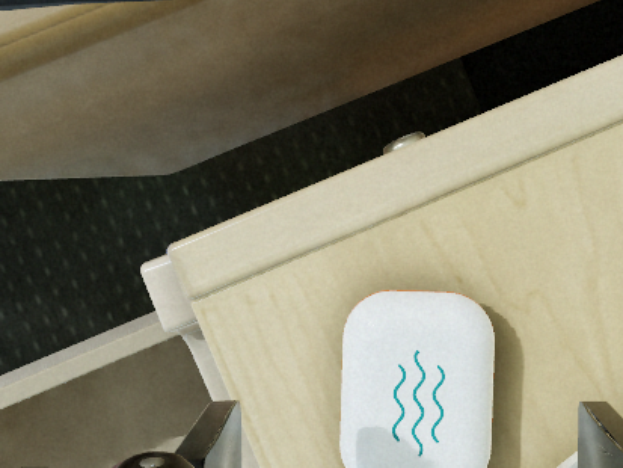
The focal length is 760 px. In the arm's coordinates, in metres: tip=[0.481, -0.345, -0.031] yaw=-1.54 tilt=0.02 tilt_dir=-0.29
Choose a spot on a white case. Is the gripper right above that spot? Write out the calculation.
White case: pixel (427, 346)
Where the gripper would land: (403, 390)
Gap right in the image ≈ 0.006 m
Gap up in the image ≈ 0.013 m
Image right, in the arm's axes = (cos(yaw), sin(yaw)) = (cos(-1.54), sin(-1.54)) = (0.031, -1.000)
Image up, in the arm's axes = (-sin(yaw), cos(yaw)) = (1.000, 0.031)
Move = gap right × image right + gap up × image up = 0.006 × (0.031, -1.000) + 0.013 × (1.000, 0.031) = (0.013, -0.006) m
Goal = tip + move = (0.481, -0.345) + (0.013, -0.006) = (0.494, -0.351) m
Length of the move = √(0.013² + (-0.006)²) = 0.014 m
Lined up (within 0.02 m)? 0.014 < 0.02, so yes
